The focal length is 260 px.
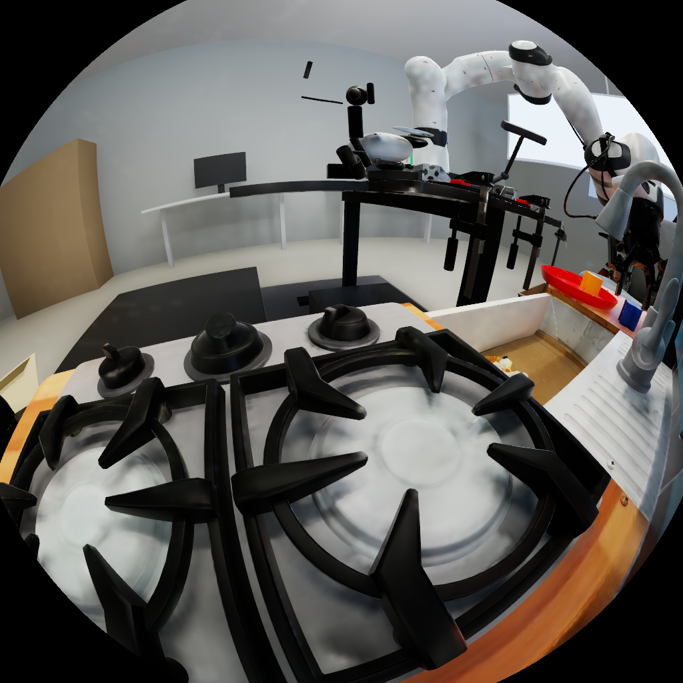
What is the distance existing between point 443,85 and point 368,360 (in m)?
0.861

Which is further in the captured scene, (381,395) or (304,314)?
(304,314)

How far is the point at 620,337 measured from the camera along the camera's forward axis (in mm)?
210

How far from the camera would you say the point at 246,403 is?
0.120 meters

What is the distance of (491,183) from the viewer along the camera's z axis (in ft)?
1.173

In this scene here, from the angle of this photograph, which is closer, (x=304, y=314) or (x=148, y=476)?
(x=148, y=476)

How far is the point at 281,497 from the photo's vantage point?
0.064 metres

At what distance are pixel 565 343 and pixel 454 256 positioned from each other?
296 millimetres

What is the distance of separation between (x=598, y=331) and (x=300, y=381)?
0.468 metres

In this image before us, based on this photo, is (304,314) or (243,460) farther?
(304,314)

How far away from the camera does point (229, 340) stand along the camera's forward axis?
133 millimetres

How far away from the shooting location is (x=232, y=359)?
0.437 ft

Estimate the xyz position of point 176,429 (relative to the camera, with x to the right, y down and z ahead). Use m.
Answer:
(-0.079, 0.042, 0.101)

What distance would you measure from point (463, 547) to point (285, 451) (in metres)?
0.076

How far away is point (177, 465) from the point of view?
0.230 ft

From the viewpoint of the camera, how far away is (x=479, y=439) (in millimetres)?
91

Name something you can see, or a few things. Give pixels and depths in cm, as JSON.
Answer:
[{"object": "red plate", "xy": [573, 281], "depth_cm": 40.2}, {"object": "blue block", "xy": [633, 318], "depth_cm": 22.1}, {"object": "stove knob", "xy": [119, 360], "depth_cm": 12.1}]

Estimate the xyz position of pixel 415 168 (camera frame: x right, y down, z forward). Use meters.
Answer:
(0.174, -0.408, 0.498)
